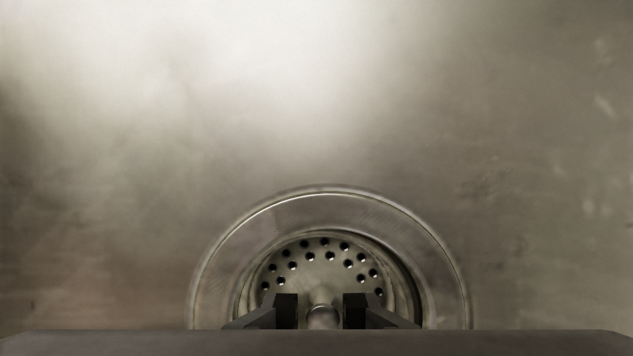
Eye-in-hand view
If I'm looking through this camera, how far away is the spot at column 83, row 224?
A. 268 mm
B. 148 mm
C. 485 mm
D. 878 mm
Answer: B.
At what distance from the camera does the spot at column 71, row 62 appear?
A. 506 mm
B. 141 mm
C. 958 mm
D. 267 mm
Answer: B.
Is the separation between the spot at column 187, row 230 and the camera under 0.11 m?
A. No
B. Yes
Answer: A.
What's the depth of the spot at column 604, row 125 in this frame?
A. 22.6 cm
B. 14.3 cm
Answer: B.
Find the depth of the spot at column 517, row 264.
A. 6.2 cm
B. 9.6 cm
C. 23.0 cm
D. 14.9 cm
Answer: D.
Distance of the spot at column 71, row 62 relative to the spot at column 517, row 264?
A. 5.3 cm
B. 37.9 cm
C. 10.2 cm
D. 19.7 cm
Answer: D.
